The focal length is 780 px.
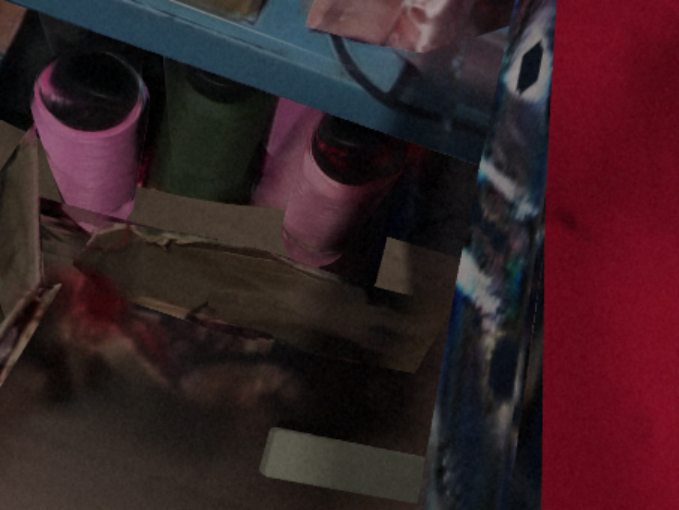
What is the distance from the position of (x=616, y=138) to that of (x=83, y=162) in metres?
0.45

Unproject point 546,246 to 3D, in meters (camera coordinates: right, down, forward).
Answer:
(0.023, -0.001, 0.087)

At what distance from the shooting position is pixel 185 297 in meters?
0.69

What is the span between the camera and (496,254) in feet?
0.33

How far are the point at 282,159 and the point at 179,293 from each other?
0.14m

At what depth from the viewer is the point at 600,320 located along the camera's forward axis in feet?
0.27

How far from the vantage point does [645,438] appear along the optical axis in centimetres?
8.0

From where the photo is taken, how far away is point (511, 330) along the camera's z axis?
0.300ft

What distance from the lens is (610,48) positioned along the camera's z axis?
0.09m

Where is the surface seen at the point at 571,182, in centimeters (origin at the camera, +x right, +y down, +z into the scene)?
(2.7, -0.8, 8.7)

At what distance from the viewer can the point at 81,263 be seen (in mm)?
626

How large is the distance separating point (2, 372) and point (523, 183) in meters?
0.47

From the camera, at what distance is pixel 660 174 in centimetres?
8.5
